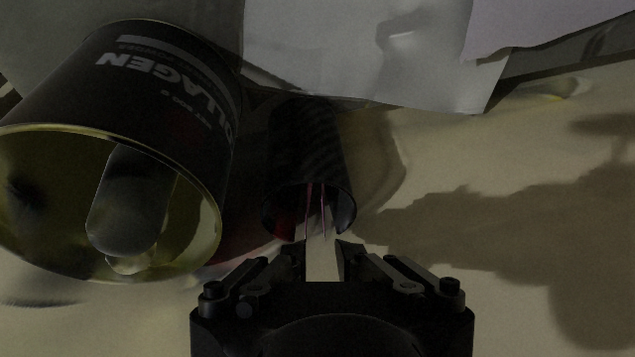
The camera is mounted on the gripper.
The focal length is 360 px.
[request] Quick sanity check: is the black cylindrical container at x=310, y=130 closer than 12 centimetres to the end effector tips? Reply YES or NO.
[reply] YES
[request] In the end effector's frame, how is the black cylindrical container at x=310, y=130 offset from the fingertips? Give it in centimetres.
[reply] left 0.6, up 7.4 and forward 4.6
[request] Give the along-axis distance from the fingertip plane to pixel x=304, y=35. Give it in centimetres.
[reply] 5.6
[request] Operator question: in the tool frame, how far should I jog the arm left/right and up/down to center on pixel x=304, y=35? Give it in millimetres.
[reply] left 10 and up 145
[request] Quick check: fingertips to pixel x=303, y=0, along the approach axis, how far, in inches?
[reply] 1.6
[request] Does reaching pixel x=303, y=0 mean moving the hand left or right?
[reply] left
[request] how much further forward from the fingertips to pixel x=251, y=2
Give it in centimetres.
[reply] 4.1
